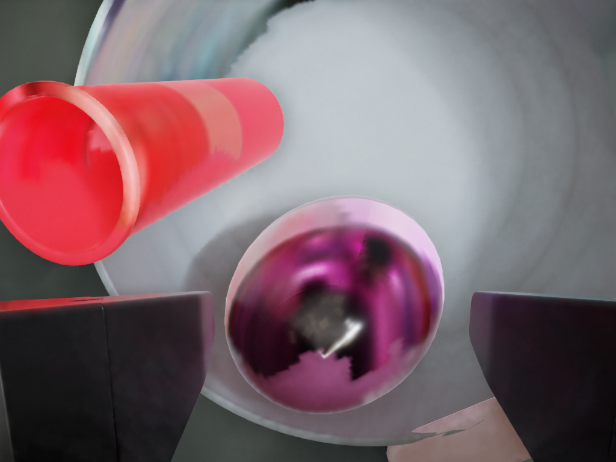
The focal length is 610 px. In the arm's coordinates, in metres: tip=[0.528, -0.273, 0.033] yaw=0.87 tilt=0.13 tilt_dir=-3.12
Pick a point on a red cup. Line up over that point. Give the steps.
Red cup: at (115, 158)
Where the gripper would land: (347, 259)
Error right in the picture ≈ -0.047 m
Error up in the picture ≈ 0.031 m
Picture right, in the arm's axes = (cos(yaw), sin(yaw)) = (cos(0.87), sin(0.87)) = (0.645, 0.764)
Picture up, in the arm's axes = (-sin(yaw), cos(yaw)) = (-0.764, 0.645)
Move = error right · picture right + error up · picture up = -0.047 · (0.645, 0.764) + 0.031 · (-0.764, 0.645) = (-0.054, -0.016) m
New position = tip + move = (0.528, -0.273) + (-0.054, -0.016) = (0.474, -0.289) m
Length of the move = √((-0.054)² + (-0.016)²) = 0.056 m
Lined up already (within 0.02 m)? 0.056 ≥ 0.02, so no
